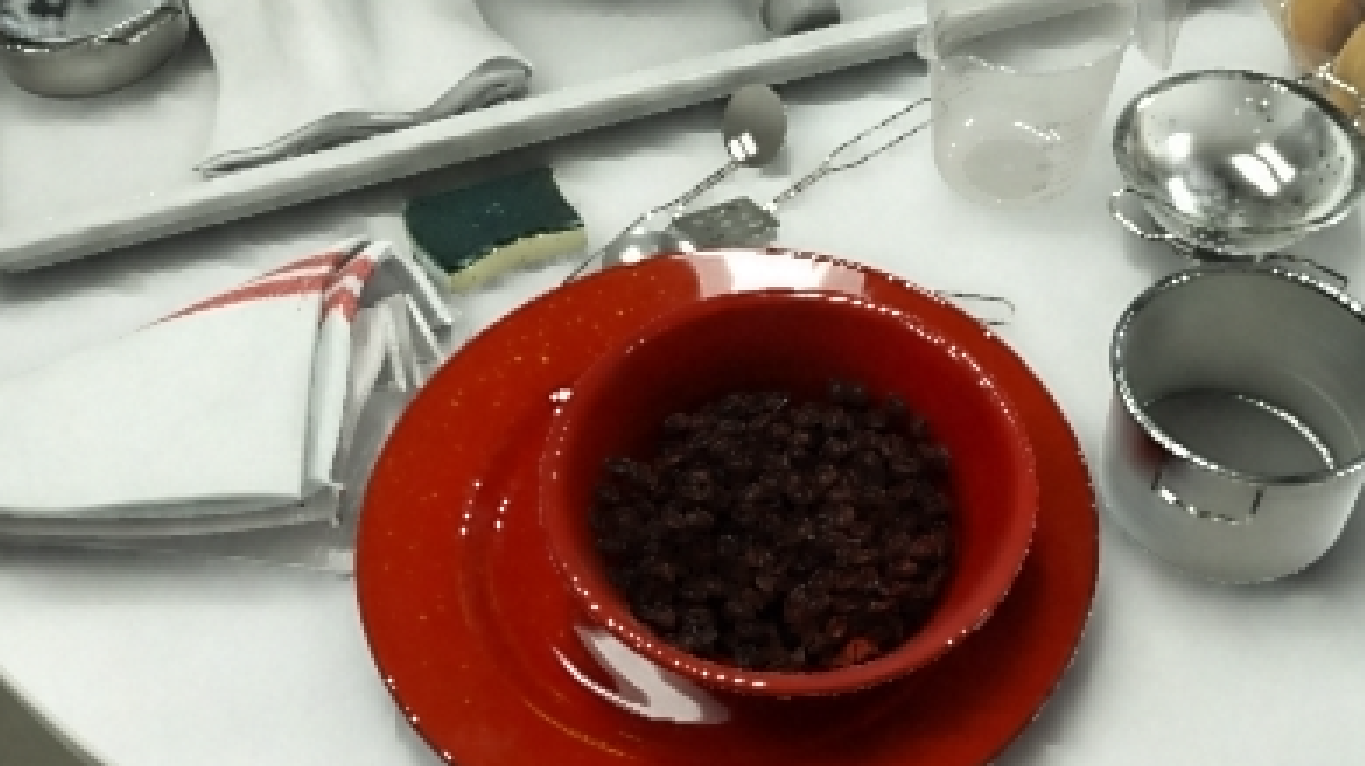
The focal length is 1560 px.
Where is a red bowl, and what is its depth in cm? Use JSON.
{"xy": [617, 403], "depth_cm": 54.6}
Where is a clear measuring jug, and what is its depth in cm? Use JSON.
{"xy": [999, 124], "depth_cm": 61.4}
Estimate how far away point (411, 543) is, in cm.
54.6
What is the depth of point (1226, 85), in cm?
65.6
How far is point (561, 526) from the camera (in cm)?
50.0
